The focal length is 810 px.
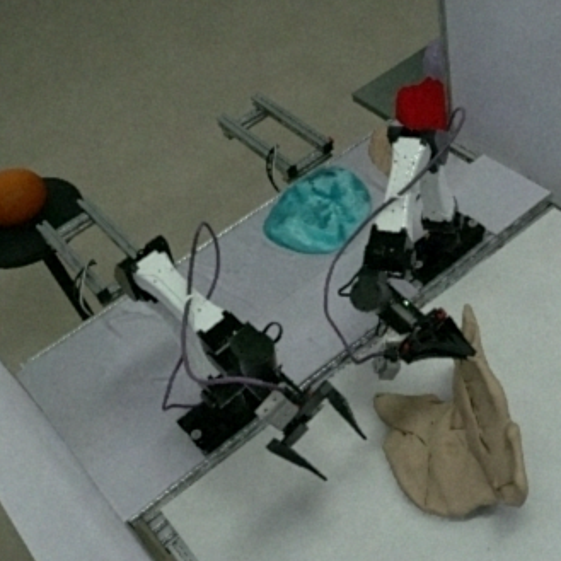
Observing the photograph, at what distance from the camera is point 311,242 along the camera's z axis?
6.312 ft

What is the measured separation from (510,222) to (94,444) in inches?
41.12

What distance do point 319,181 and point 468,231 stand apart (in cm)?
39.2

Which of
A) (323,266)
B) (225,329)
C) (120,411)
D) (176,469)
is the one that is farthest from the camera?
(323,266)

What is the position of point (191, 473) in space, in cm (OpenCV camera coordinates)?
(-17.4, 38.0, 161.3)

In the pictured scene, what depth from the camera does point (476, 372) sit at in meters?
1.381

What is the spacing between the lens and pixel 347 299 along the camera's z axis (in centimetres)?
181.4

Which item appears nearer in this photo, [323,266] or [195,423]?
[195,423]

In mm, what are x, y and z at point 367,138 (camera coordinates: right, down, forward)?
(233, -379, 2169)

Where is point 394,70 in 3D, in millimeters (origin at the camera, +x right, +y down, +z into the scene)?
(333, -612, 2361)

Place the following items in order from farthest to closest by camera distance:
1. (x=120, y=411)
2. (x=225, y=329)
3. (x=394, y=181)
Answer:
(x=120, y=411) → (x=394, y=181) → (x=225, y=329)

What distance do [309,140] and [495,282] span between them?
711mm

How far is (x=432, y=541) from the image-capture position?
1404 mm

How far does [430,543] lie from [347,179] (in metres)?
0.950

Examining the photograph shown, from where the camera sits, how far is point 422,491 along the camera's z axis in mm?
1449

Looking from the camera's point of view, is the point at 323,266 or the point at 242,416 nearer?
the point at 242,416

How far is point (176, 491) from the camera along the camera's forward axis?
1.608 metres

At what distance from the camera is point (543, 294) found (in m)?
1.707

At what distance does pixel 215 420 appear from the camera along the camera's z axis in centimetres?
164.7

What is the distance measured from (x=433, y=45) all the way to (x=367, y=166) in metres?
0.475

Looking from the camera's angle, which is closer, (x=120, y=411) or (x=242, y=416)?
(x=242, y=416)

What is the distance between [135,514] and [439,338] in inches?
27.08

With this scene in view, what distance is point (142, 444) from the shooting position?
1683mm
